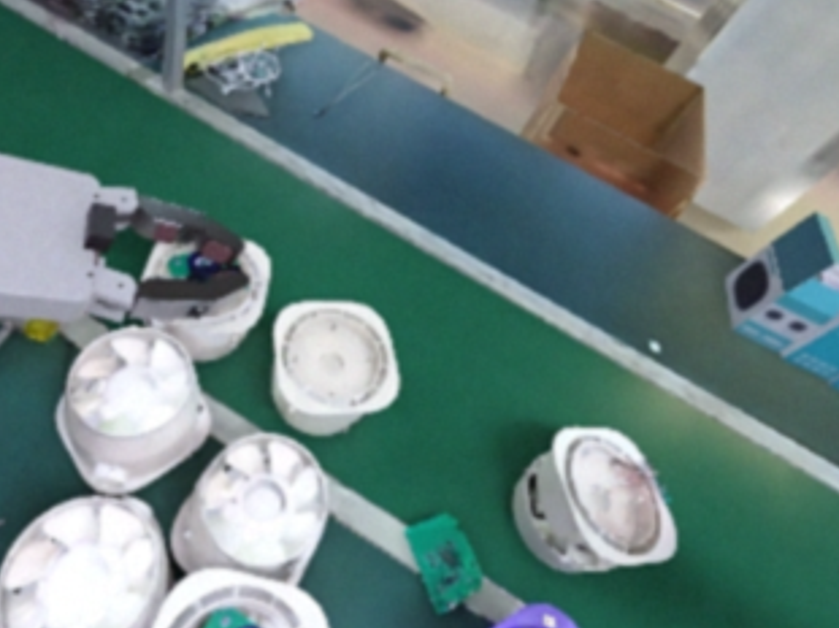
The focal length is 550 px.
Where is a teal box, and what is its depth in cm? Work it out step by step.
Position in the image: (769, 312)
Edges: (763, 247), (817, 327)
Size in pixels = sqrt((817 - 763)^2 + (327 - 247)^2) = 97 px
Actual size ≈ 15.8 cm
Distance from the camera = focal length * actual size / size in pixels = 550 * 15.8 / 97 = 89.6 cm
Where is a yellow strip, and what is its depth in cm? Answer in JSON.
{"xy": [282, 33], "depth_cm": 117.3}
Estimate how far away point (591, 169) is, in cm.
143.9
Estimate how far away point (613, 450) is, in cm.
64.0
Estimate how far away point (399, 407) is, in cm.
71.4
